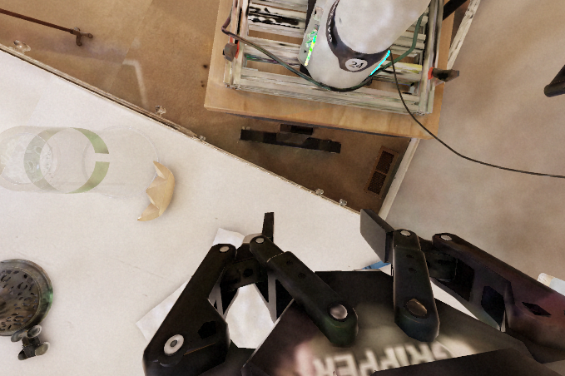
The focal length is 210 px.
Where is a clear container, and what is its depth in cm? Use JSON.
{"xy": [30, 151], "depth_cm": 16.6}
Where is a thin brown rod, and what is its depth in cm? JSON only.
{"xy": [76, 32], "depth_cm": 121.3}
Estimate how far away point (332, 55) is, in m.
0.377
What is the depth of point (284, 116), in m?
0.513
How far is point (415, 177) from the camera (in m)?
1.245
